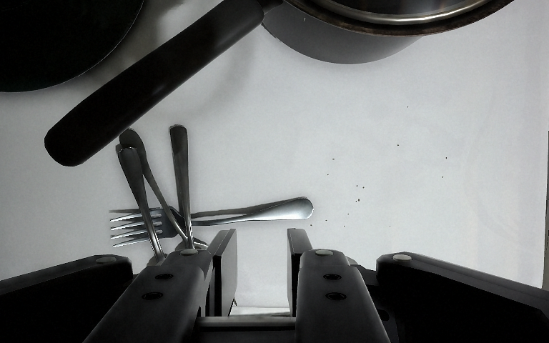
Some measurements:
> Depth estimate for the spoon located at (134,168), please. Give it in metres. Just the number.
0.325
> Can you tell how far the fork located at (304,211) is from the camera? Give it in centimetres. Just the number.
33.7
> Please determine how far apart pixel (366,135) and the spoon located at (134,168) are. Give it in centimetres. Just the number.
20.2
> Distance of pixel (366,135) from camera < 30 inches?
yes
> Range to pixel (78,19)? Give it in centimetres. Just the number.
31.6
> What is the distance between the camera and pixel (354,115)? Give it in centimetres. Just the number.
34.0
